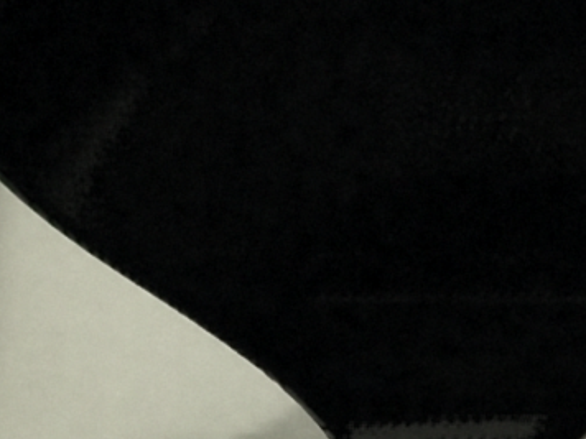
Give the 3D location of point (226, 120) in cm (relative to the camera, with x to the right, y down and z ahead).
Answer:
(-0.4, -0.5, 8.1)

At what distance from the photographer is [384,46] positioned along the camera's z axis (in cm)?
8.1

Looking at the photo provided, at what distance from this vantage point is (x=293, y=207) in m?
0.08

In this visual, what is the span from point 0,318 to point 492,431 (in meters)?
0.22

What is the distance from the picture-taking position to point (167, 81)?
79 millimetres

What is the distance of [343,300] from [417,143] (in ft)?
0.03

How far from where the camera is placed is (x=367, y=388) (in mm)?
92

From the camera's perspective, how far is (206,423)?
298mm

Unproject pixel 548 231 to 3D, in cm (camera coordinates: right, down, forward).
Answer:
(1.5, 0.1, 8.5)

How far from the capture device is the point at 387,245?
86 mm

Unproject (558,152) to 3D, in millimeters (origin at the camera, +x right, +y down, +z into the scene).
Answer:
(15, -4, 83)

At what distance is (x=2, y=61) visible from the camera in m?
0.07

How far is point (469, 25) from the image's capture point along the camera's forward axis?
8.1 cm

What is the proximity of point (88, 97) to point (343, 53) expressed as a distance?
1.4cm

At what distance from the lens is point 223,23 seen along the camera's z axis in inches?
3.08
